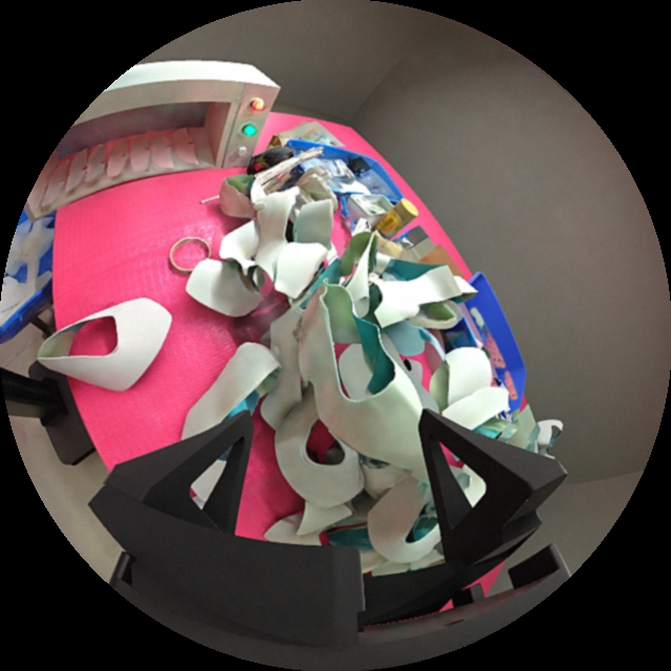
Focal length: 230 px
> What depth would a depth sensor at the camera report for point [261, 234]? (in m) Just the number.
0.393
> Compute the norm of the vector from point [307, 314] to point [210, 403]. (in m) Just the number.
0.190
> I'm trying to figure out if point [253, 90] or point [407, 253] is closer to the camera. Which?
point [253, 90]
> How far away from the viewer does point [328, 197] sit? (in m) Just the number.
0.491
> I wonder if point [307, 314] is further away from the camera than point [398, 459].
Yes.
